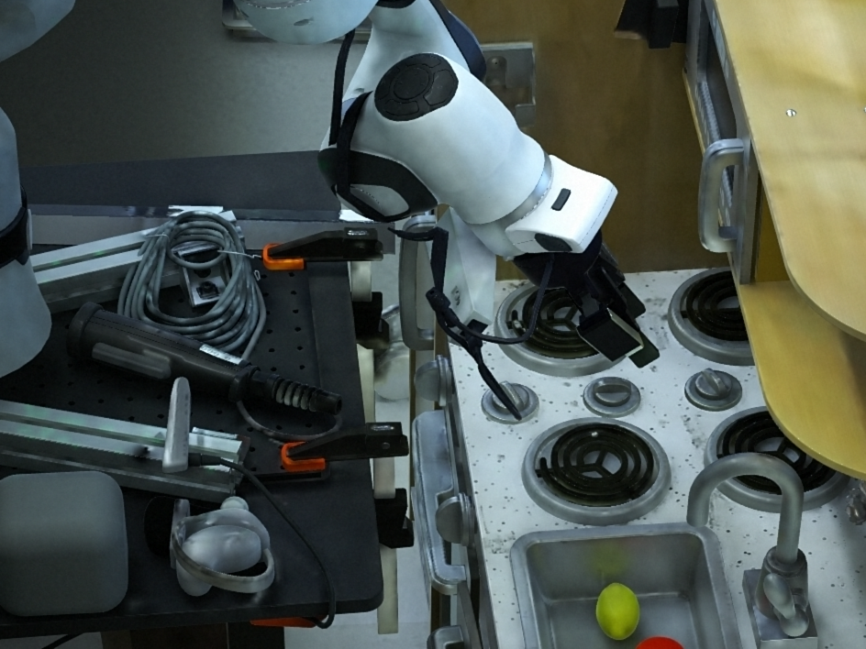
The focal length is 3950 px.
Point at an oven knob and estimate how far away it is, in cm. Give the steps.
Position in the image: (446, 526)
Edge pixels: (451, 497), (451, 542)
Span in the image = 542 − 497 = 45 px
Real span ≈ 4.4 cm
Depth = focal length × real span ÷ span in the image = 3950 × 4.4 ÷ 45 = 386.2 cm
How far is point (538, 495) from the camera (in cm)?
357.4
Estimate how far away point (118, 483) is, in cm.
335.7
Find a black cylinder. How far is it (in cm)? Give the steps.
Position in the image: (104, 333)
Edge pixels: (68, 326), (342, 404)
Span in the image = √((342 − 68)² + (404 − 326)²) = 285 px
Real span ≈ 25.6 cm
Depth = focal length × real span ÷ span in the image = 3950 × 25.6 ÷ 285 = 354.8 cm
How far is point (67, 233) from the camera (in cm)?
362.2
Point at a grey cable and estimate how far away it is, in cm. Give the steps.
Position in the image: (138, 292)
Edge pixels: (137, 253), (263, 298)
Span in the image = √((263 − 137)² + (298 − 253)²) = 134 px
Real span ≈ 11.9 cm
Depth = focal length × real span ÷ span in the image = 3950 × 11.9 ÷ 134 = 350.8 cm
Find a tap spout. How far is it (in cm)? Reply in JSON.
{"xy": [788, 553], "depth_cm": 341.3}
